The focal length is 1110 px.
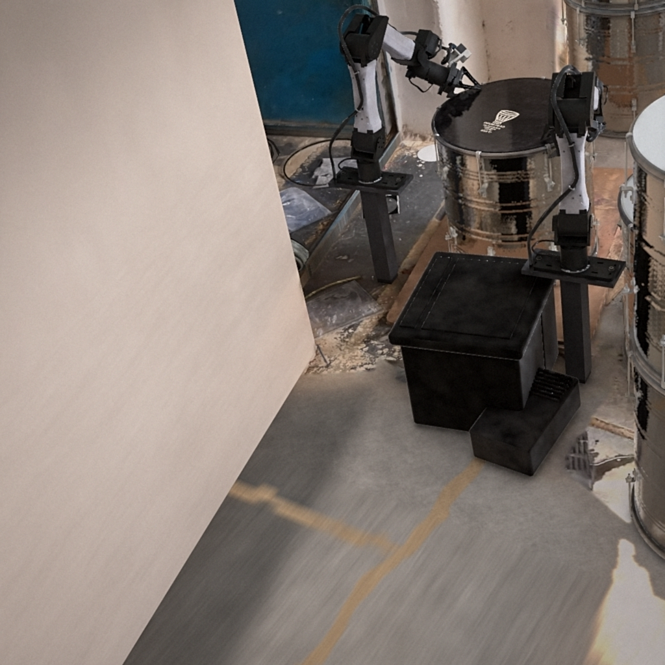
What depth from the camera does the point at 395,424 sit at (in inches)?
110.21

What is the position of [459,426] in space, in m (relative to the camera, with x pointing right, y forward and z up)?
(0.312, 2.721, -0.232)

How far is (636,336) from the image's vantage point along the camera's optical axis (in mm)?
2136

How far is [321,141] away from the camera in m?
4.06

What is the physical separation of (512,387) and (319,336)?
741mm

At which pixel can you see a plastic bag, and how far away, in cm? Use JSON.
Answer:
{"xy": [343, 299], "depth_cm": 324.7}

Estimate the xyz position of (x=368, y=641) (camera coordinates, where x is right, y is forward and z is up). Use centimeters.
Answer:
(7.5, 229.4, -63.9)

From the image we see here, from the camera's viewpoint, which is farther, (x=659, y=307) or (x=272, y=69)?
(x=272, y=69)

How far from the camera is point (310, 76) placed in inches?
155.34

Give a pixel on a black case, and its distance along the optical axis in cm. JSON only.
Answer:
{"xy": [523, 432], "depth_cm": 255.6}

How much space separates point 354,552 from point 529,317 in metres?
0.67

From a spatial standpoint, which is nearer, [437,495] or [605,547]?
[605,547]

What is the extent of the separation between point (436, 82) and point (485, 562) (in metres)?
1.43

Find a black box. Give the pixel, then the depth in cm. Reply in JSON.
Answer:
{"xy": [469, 354], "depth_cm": 255.8}

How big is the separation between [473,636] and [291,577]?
17.17 inches

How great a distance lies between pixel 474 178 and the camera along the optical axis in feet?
9.69

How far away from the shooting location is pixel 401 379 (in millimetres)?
2933

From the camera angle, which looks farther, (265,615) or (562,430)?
(562,430)

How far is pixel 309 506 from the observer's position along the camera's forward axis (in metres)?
2.63

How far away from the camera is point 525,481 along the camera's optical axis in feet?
8.43
